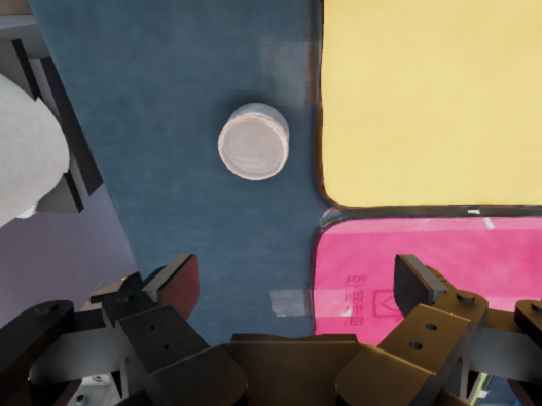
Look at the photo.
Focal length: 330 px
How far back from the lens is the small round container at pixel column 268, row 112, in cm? ~27.9 cm
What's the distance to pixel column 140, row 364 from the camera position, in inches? ~2.6 in
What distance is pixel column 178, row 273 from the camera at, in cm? ~12.4 cm
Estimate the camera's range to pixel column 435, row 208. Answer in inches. ~13.3 in
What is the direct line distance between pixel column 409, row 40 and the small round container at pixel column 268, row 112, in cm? ~12.7 cm
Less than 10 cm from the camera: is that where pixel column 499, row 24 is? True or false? False
